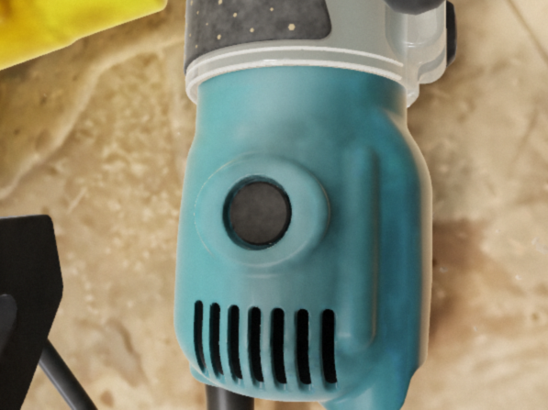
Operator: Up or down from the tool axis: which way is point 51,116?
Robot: For pointing at point 51,116, the required vertical shift in the gripper frame is down.
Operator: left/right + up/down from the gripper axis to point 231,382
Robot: Aligning the claw with point 231,382 in the tool frame takes 2.1 centimeters to the left and 5.0 centimeters down.
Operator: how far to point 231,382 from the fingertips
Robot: 6.1 centimeters in a straight line.
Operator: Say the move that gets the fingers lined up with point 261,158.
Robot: Adjust 1.3 centimeters to the left and 0.1 centimeters up.
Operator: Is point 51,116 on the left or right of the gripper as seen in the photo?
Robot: Confirmed: left.
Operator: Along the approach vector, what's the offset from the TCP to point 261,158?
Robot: About 4.3 centimeters.
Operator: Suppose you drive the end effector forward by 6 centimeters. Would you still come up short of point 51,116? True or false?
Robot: true
